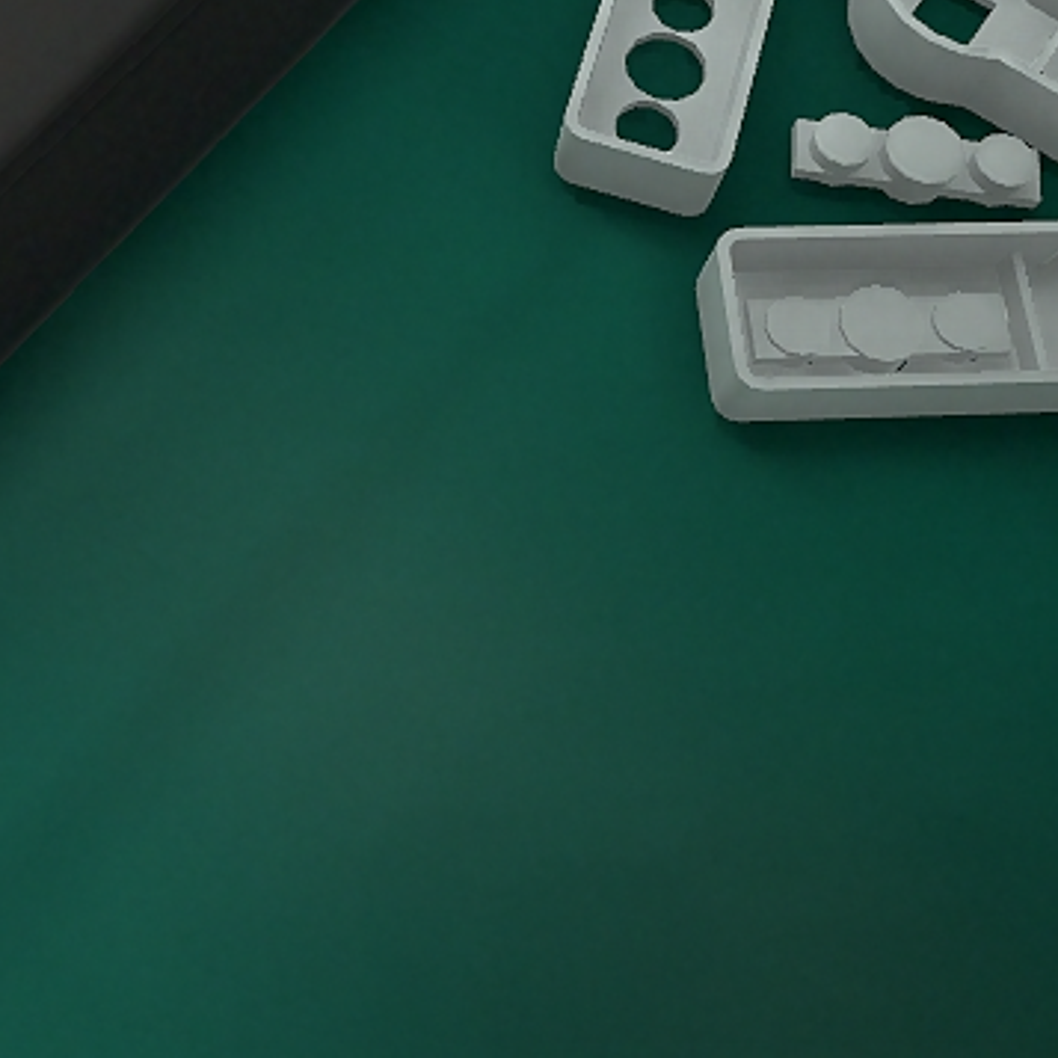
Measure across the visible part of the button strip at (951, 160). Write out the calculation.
Physical size ≈ 2.5 cm
Opposite edges: (791, 155), (1039, 164)
Size in the image = √((1039 − 791)² + (164 − 155)²) = 248 px
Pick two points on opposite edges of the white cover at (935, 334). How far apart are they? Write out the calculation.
Physical size ≈ 1.9 cm
Opposite edges: (935, 225), (935, 414)
Size in the image = 414 − 225 = 189 px
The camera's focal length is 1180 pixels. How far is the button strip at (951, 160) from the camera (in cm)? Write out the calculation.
Depth = focal length × physical size ÷ size in the image = 1180 × 2.5 ÷ 248 = 11.9 cm
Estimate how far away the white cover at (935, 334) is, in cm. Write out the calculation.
Depth = focal length × physical size ÷ size in the image = 1180 × 1.9 ÷ 189 = 11.9 cm
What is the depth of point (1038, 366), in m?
0.12
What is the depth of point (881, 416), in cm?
11.7
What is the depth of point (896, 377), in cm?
11.0
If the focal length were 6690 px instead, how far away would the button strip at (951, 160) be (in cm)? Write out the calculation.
Depth = focal length × physical size ÷ size in the image = 6690 × 2.5 ÷ 248 = 67.4 cm
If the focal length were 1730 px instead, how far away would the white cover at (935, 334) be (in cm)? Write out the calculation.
Depth = focal length × physical size ÷ size in the image = 1730 × 1.9 ÷ 189 = 17.4 cm
